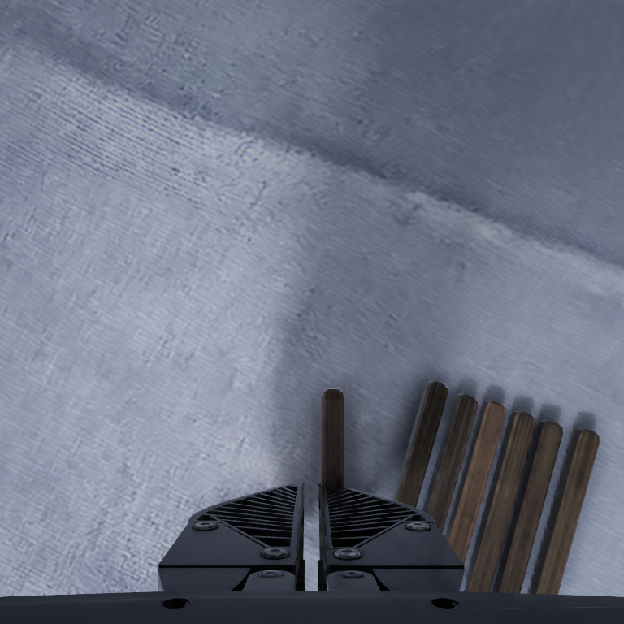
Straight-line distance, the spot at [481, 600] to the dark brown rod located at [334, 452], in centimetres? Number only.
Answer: 11.8
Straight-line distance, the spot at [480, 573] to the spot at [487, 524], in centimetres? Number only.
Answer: 1.4
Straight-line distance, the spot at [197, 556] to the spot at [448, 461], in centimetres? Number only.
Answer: 9.4
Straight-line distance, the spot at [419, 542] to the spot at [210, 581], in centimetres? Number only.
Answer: 4.2
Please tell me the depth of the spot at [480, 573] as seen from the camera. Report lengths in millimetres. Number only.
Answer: 189
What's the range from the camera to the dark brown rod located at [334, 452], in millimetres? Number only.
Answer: 178
